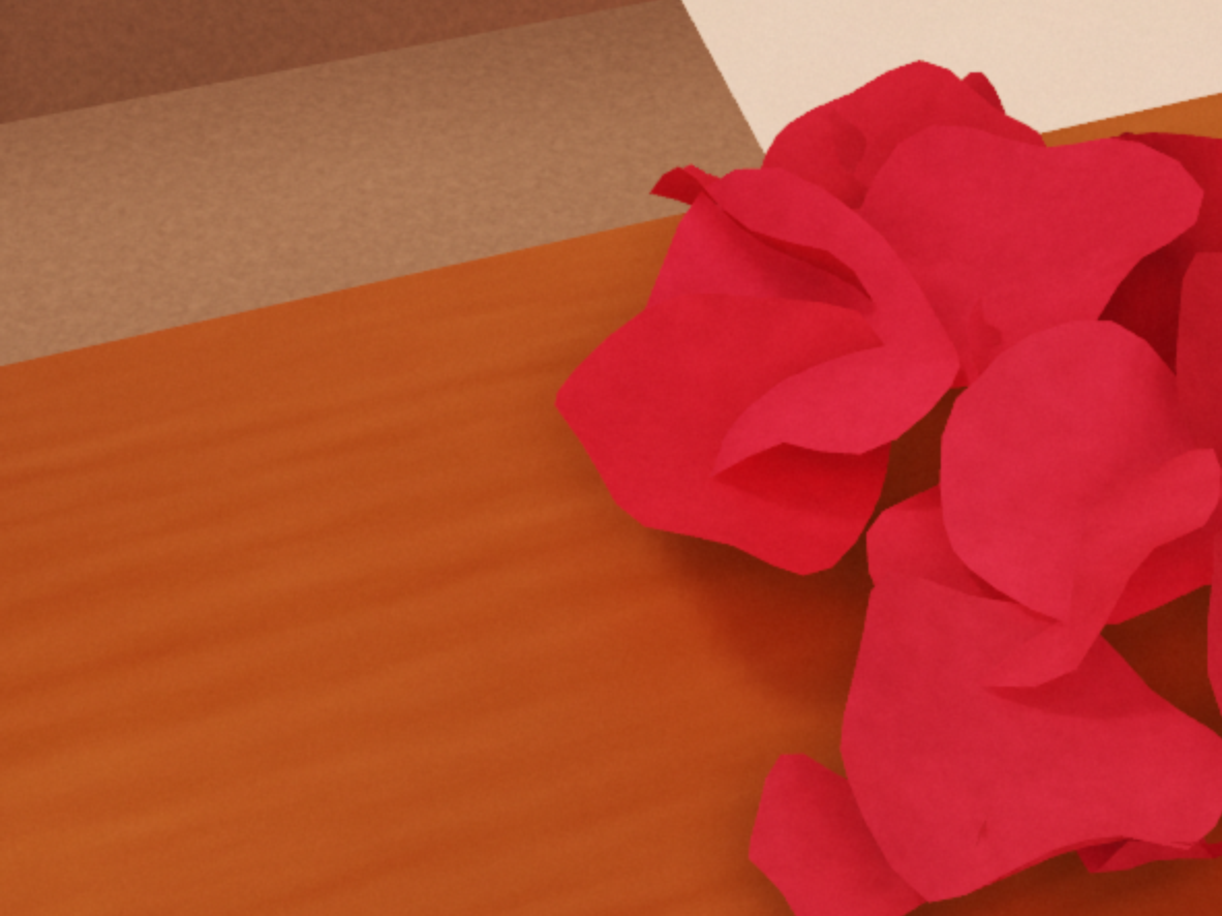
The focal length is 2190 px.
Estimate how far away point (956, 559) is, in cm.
24.6
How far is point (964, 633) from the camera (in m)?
0.232
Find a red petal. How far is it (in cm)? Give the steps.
Position in the image: (939, 639)
Edges: (844, 718), (1219, 816)
Size in the image = √((1219 − 844)² + (816 − 718)²) = 388 px
True size ≈ 3.9 cm
Depth = focal length × true size ÷ size in the image = 2190 × 3.9 ÷ 388 = 22.0 cm
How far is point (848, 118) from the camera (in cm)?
29.9
